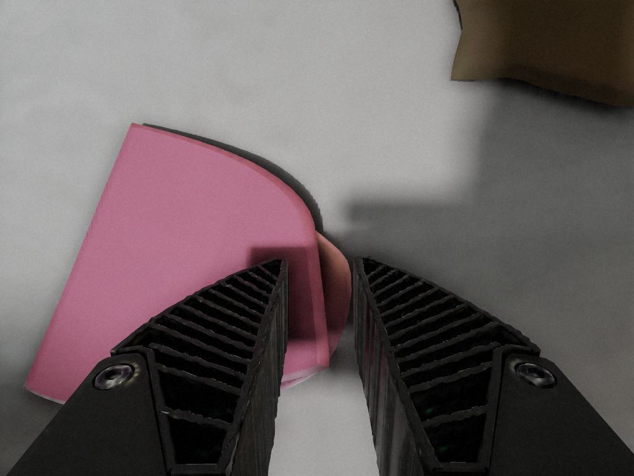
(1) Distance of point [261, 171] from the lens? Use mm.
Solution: Point [261, 171] sits about 106 mm away.
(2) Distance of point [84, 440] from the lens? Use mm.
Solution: Point [84, 440] sits about 41 mm away.
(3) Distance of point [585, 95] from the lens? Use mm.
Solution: Point [585, 95] sits about 113 mm away.
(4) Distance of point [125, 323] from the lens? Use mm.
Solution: Point [125, 323] sits about 104 mm away.
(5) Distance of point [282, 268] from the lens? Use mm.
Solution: Point [282, 268] sits about 88 mm away.
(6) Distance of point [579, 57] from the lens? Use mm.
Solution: Point [579, 57] sits about 110 mm away.
